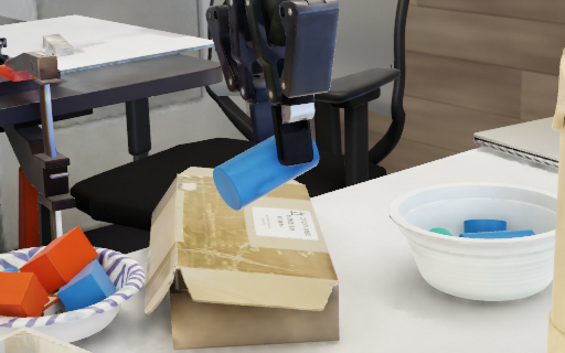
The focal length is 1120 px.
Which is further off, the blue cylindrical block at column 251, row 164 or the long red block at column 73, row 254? long red block
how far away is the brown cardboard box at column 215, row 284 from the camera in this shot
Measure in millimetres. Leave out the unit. 791
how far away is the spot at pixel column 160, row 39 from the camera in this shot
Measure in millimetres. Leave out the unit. 1199
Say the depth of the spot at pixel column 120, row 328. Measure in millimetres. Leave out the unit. 856
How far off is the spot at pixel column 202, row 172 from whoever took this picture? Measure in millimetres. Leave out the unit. 1051
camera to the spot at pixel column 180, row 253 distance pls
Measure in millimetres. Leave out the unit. 829
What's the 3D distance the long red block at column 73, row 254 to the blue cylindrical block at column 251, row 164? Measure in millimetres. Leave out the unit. 248
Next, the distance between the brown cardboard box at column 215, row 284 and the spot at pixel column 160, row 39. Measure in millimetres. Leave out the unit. 472
